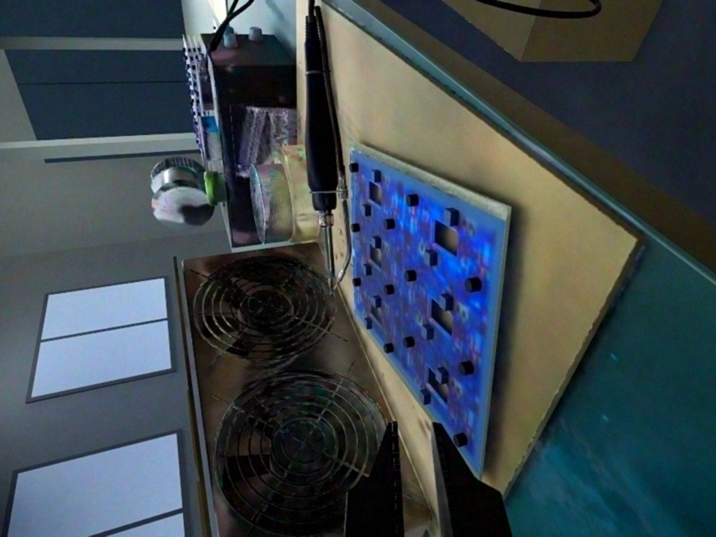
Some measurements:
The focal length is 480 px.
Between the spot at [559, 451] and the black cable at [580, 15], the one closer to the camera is the spot at [559, 451].
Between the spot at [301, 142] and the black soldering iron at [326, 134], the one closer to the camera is the black soldering iron at [326, 134].
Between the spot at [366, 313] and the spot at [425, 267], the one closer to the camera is the spot at [425, 267].
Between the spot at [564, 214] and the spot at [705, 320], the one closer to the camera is the spot at [705, 320].
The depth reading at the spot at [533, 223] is 159 mm.
